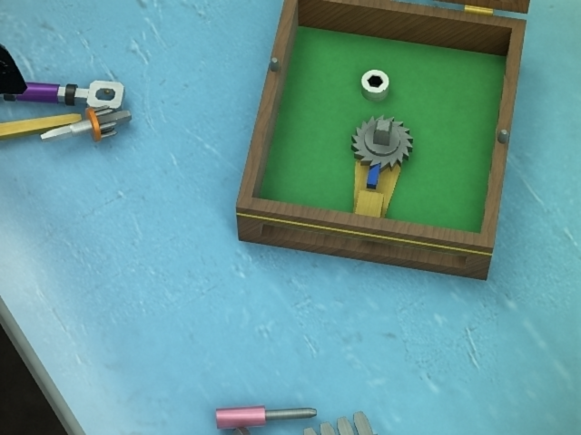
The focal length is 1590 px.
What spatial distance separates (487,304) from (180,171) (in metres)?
0.21

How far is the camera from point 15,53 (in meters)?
1.03

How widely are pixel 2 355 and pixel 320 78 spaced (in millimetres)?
883

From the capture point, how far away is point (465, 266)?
36.65 inches

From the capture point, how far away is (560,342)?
92.5cm

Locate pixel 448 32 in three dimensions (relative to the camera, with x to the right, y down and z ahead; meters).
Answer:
(0.098, -0.116, 0.994)

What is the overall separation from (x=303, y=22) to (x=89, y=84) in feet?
0.47

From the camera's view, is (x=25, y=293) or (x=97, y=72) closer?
(x=25, y=293)

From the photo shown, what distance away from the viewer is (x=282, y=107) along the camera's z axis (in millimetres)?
989

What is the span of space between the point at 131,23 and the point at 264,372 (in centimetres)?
26.2

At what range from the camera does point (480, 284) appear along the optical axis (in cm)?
94.3

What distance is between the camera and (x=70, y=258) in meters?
0.95

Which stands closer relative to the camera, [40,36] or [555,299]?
[555,299]

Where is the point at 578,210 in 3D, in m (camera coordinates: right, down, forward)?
(0.175, -0.004, 0.967)

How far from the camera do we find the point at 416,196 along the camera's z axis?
3.140 feet

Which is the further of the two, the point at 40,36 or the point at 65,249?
the point at 40,36

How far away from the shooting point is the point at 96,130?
3.204 ft

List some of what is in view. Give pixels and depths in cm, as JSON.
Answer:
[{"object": "case", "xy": [386, 136], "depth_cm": 95.1}, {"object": "pin", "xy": [231, 420], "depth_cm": 89.2}, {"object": "comb", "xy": [359, 420], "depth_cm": 89.9}]
